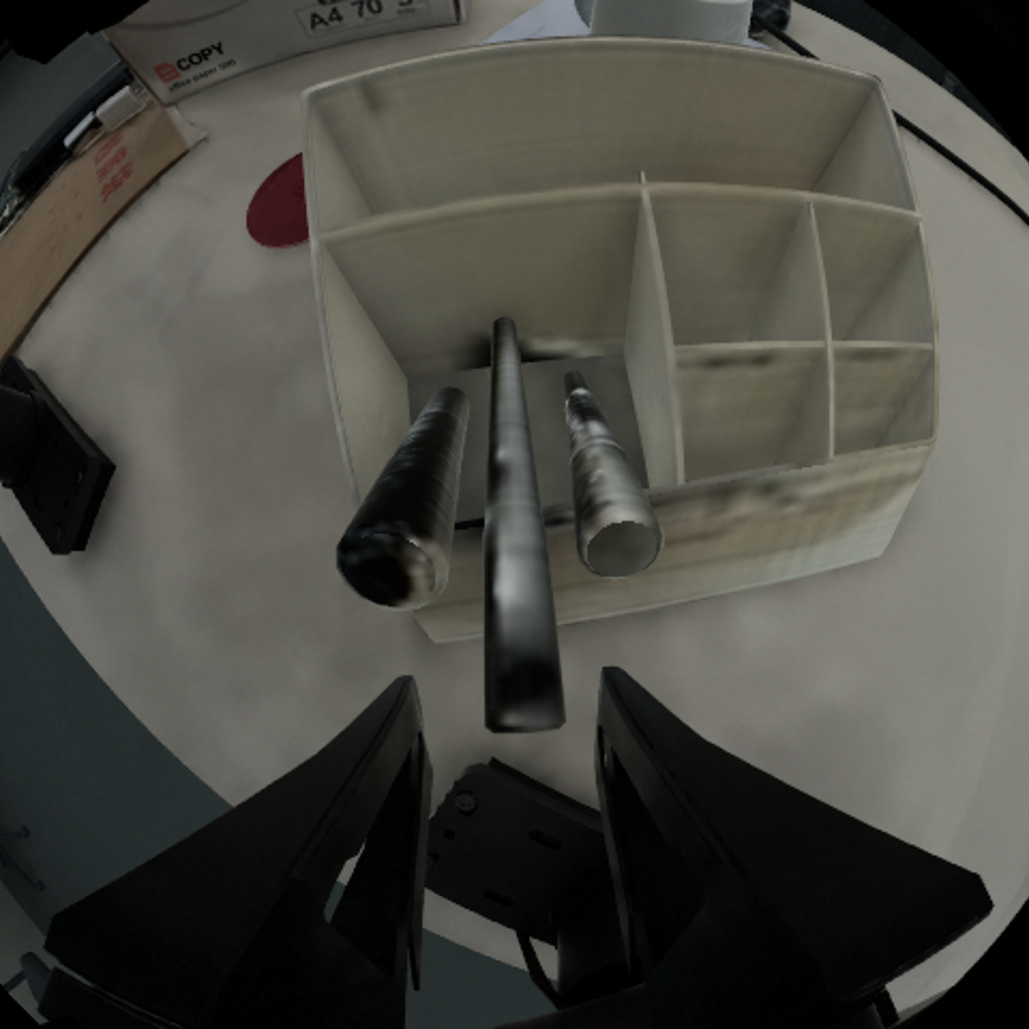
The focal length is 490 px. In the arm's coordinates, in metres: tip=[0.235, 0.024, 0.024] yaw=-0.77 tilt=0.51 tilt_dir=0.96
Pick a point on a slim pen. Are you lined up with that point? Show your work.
Slim pen: pixel (528, 689)
Where the gripper would land: (510, 685)
Error right in the image: about 0.004 m
Error up in the image: about -0.001 m
Image right, in the arm's axes = (cos(yaw), sin(yaw)) = (cos(-0.77), sin(-0.77)) = (0.718, -0.696)
Image up, in the arm's axes = (-sin(yaw), cos(yaw)) = (0.696, 0.718)
Move = error right * image right + error up * image up = 0.004 * (0.718, -0.696) + (-0.001) * (0.696, 0.718) = (0.002, -0.004) m
Goal = tip + move = (0.235, 0.024) + (0.002, -0.004) = (0.237, 0.020) m
Length of the move = sqrt(0.002^2 + (-0.004)^2) = 0.004 m
Lined up (within 0.02 m)? 0.004 < 0.02, so yes
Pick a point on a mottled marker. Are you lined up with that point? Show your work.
Mottled marker: pixel (599, 485)
Where the gripper would land: (510, 685)
Error right in the image: about 0.023 m
Error up in the image: about 0.046 m
Image right, in the arm's axes = (cos(yaw), sin(yaw)) = (cos(-0.77), sin(-0.77)) = (0.718, -0.696)
Image up, in the arm's axes = (-sin(yaw), cos(yaw)) = (0.696, 0.718)
Move = error right * image right + error up * image up = 0.023 * (0.718, -0.696) + 0.046 * (0.696, 0.718) = (0.049, 0.017) m
Goal = tip + move = (0.235, 0.024) + (0.049, 0.017) = (0.284, 0.041) m
Length of the move = sqrt(0.049^2 + 0.017^2) = 0.052 m
Lined up (within 0.02 m)? 0.052 >= 0.02, so no
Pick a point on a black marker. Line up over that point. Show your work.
Black marker: pixel (382, 571)
Where the gripper would land: (510, 685)
Error right in the image: about -0.030 m
Error up in the image: about 0.028 m
Image right, in the arm's axes = (cos(yaw), sin(yaw)) = (cos(-0.77), sin(-0.77)) = (0.718, -0.696)
Image up, in the arm's axes = (-sin(yaw), cos(yaw)) = (0.696, 0.718)
Move = error right * image right + error up * image up = -0.030 * (0.718, -0.696) + 0.028 * (0.696, 0.718) = (-0.002, 0.041) m
Goal = tip + move = (0.235, 0.024) + (-0.002, 0.041) = (0.233, 0.065) m
Length of the move = sqrt((-0.002)^2 + 0.041^2) = 0.041 m
Lined up already (within 0.02 m)? 0.041 >= 0.02, so no
